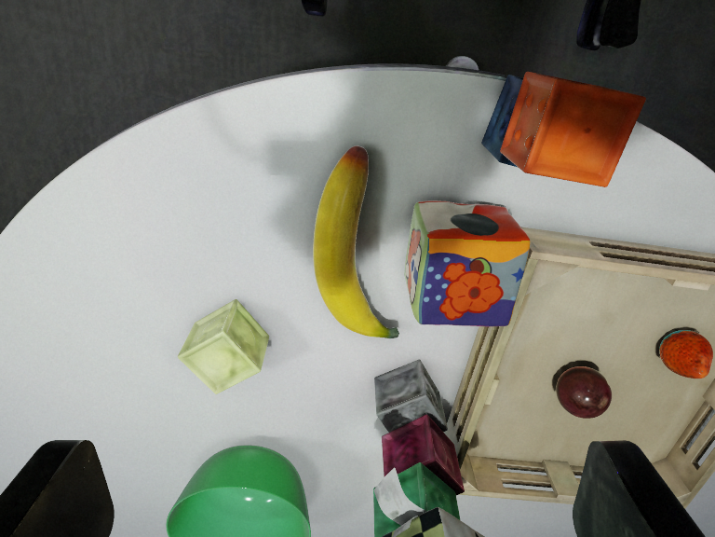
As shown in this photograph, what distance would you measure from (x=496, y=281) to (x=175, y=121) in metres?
0.280

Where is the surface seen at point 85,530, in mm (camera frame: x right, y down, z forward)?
(-45, 43, 77)

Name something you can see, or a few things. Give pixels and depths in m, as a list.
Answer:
- yellow banana (339,296): 0.405 m
- colourful picture cube (445,254): 0.339 m
- dark grey block (416,398): 0.442 m
- lime green block (209,353): 0.416 m
- orange block (561,143): 0.275 m

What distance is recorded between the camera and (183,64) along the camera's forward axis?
1032 millimetres

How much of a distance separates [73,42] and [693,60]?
1.366m

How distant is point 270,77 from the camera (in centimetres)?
36.1

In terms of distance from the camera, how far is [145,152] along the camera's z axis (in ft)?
1.247

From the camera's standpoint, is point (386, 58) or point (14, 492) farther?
point (386, 58)

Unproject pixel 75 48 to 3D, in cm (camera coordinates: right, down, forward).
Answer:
(-61.5, -47.9, 101.5)

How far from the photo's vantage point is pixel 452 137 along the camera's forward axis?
1.236ft

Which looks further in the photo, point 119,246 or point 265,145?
point 119,246

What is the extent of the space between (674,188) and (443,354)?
0.841 feet

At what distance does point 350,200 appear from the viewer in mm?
368

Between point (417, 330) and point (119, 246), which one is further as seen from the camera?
point (417, 330)

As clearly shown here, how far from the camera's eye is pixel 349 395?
0.511 m

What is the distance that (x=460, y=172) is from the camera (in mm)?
391

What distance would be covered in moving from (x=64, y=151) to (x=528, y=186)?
3.733 ft

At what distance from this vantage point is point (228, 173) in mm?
390
